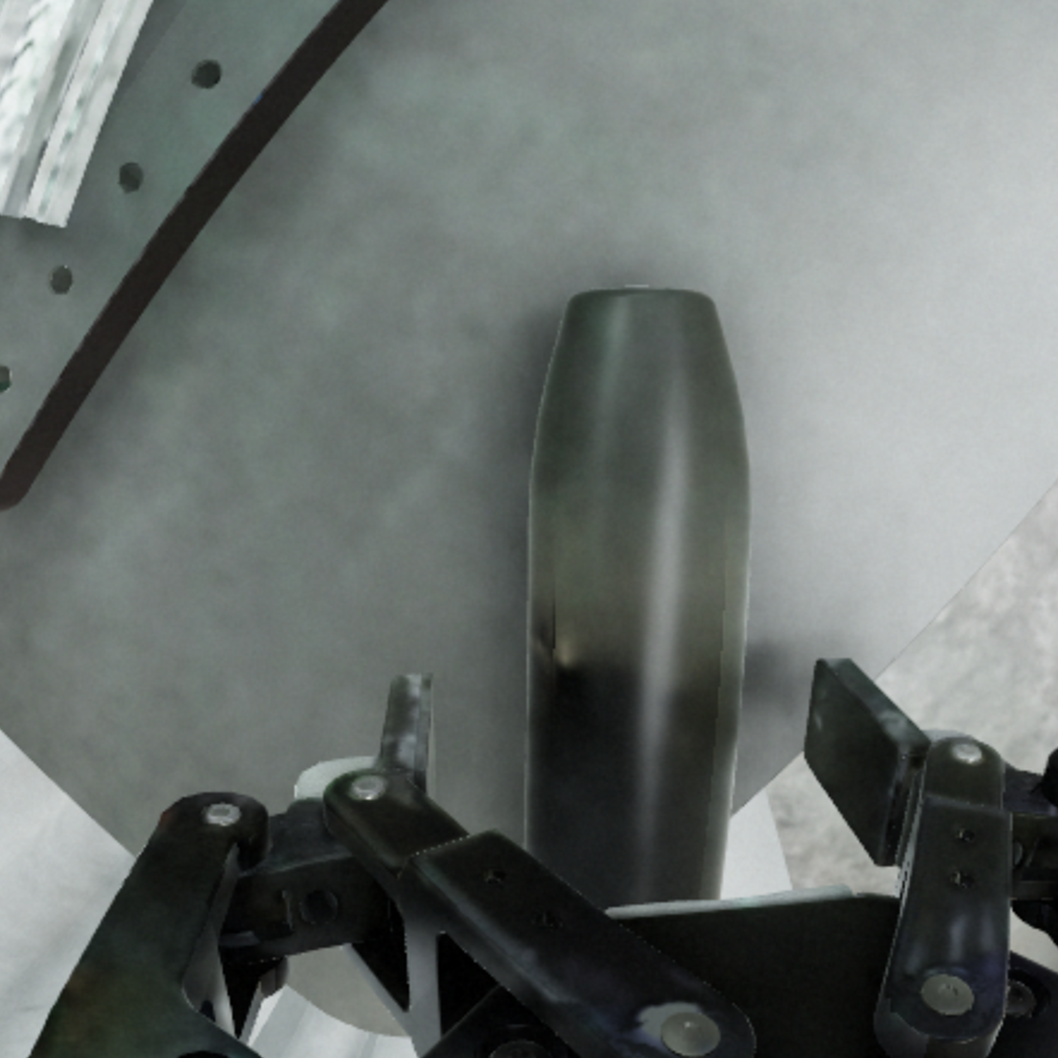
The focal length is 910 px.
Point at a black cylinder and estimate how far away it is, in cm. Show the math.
Location: (613, 625)
Edges: (529, 597), (749, 601)
Apparent span = √((749 − 529)² + (601 − 597)²) = 220 px
Physical span ≈ 3.7 cm
Distance from the camera = focal length × physical span ÷ apparent span = 910 × 3.7 ÷ 220 = 15.3 cm
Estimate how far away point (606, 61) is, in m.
0.16
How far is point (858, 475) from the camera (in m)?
0.17
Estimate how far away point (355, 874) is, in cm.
11.2
